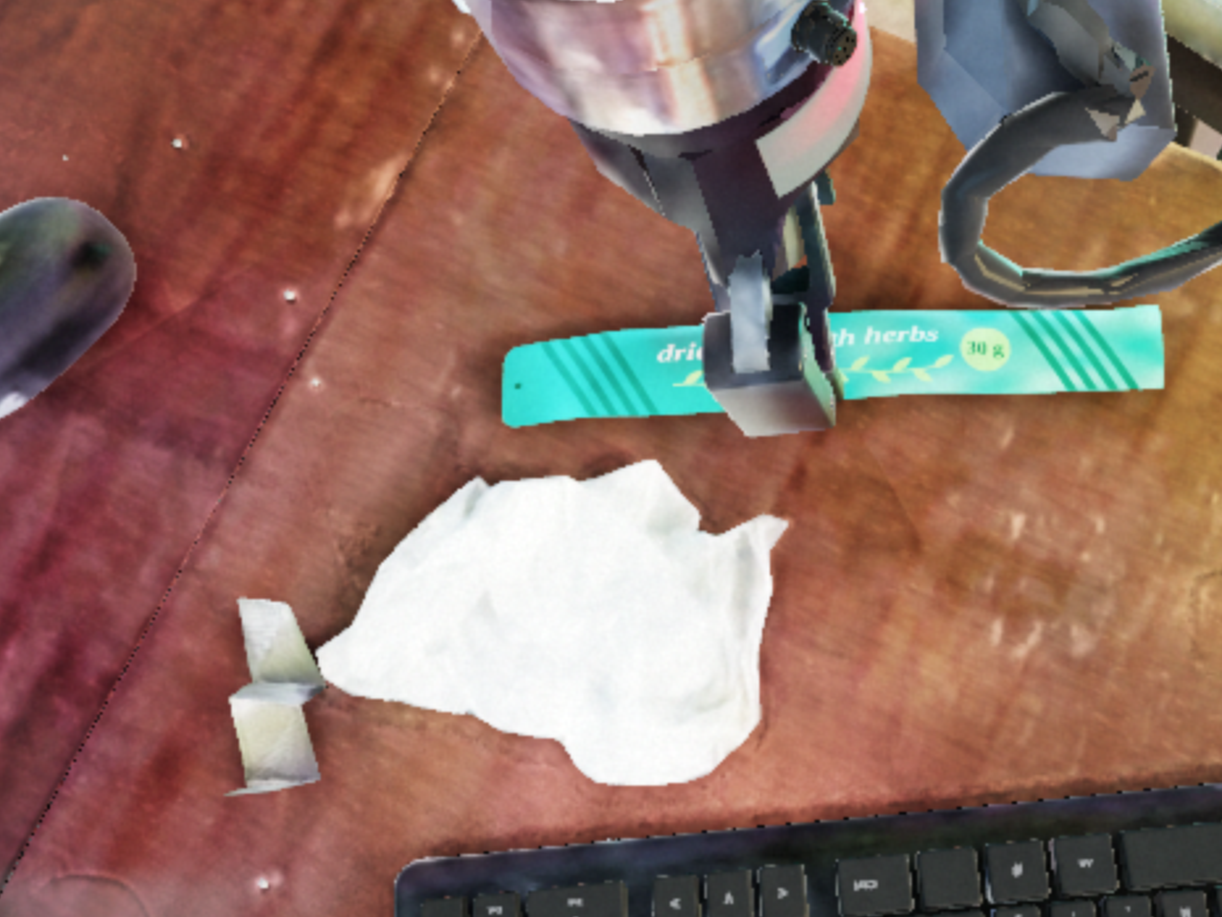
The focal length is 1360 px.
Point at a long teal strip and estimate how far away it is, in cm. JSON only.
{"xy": [1084, 342], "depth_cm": 51.7}
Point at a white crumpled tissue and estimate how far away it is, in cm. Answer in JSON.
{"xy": [545, 592], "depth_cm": 50.9}
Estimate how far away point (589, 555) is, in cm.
51.0
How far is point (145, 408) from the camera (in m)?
0.543
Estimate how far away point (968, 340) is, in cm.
51.7
